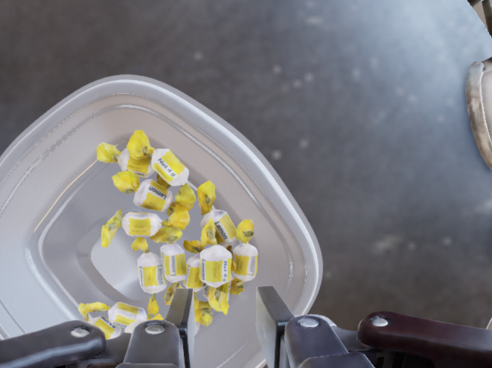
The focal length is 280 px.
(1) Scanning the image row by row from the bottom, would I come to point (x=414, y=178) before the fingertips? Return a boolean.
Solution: false
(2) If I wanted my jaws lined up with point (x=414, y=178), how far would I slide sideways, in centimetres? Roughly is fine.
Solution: 18 cm to the right
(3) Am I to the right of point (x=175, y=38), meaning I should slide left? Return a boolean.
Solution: true
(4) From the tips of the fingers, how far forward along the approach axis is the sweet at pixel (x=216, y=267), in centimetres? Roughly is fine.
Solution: 4 cm
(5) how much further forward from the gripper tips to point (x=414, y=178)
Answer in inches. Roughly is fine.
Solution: 4 in
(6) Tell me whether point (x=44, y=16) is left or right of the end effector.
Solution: left
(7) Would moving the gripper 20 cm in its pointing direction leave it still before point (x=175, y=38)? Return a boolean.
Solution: false
